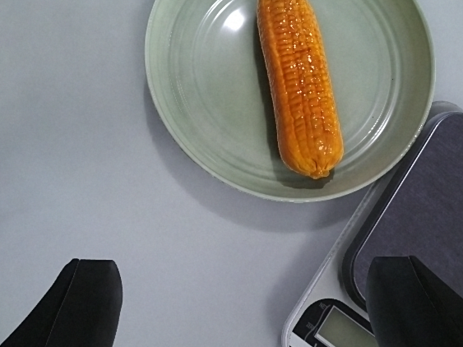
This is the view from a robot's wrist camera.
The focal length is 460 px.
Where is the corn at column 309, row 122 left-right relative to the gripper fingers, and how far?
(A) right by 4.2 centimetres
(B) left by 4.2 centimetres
(A)
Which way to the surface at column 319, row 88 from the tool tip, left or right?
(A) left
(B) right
(B)
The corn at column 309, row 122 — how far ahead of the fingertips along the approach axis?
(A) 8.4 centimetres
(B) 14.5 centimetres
(B)
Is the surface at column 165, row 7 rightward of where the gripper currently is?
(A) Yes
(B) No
(B)
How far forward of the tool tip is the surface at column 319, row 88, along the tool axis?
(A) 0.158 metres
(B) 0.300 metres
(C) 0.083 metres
(A)
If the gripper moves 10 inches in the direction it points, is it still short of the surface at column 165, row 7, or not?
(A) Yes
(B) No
(B)
